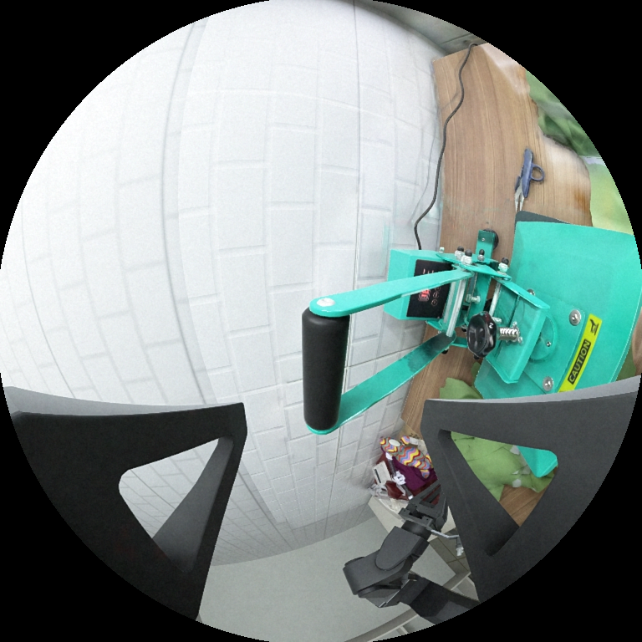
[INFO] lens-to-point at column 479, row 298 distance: 290 millimetres
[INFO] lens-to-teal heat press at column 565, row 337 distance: 146 millimetres
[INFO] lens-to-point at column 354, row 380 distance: 606 millimetres
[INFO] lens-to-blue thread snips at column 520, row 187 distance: 254 millimetres
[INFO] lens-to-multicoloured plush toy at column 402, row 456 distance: 692 millimetres
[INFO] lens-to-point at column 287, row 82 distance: 238 millimetres
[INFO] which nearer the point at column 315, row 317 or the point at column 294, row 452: the point at column 315, row 317
